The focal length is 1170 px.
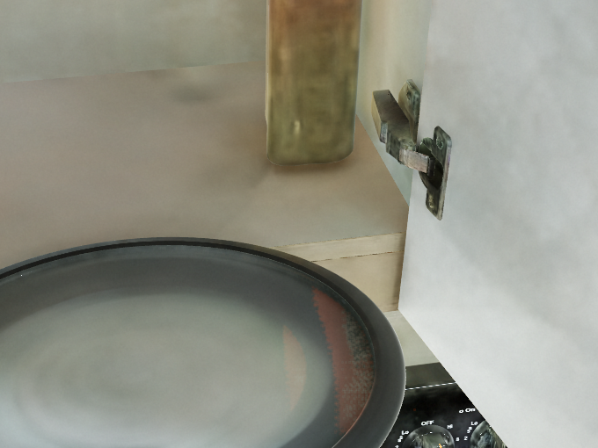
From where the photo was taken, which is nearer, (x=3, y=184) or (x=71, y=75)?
(x=3, y=184)

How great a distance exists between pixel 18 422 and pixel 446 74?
32.4 cm

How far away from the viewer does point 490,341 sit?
0.721 m

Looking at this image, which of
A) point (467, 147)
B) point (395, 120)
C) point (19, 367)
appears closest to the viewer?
point (19, 367)

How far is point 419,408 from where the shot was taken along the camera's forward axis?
1142 mm

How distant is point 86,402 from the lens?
608 millimetres

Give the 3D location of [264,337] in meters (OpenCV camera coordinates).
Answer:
(-0.020, 0.065, 0.660)

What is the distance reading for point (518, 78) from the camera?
0.638 m

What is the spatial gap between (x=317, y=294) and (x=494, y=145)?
0.442 feet

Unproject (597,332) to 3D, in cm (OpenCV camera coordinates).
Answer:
(15.6, 5.7, 61.2)

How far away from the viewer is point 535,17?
24.10 inches

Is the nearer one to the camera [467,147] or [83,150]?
[467,147]

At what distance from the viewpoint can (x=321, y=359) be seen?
0.637 meters

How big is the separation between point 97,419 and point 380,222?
29.1cm

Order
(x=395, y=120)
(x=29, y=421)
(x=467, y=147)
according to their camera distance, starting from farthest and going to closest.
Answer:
(x=395, y=120)
(x=467, y=147)
(x=29, y=421)

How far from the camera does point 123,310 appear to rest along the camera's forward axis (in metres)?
0.690

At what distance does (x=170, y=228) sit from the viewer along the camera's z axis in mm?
803

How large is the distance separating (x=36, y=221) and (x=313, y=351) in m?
0.260

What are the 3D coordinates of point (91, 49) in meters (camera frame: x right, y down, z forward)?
(-0.174, -0.146, 0.977)

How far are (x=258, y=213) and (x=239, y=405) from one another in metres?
0.241

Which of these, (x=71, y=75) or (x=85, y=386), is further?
(x=71, y=75)

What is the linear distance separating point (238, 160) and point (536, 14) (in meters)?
0.323

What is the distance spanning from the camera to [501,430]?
0.728 meters
